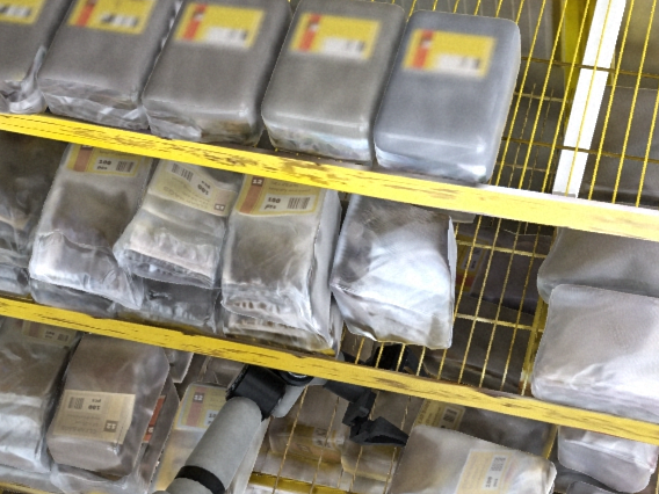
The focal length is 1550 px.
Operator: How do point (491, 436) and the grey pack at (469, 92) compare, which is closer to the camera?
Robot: the grey pack at (469, 92)
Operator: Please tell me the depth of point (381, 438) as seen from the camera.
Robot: 6.7 ft
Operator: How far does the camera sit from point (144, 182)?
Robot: 6.2 ft
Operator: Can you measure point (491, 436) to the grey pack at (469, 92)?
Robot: 1.8 ft
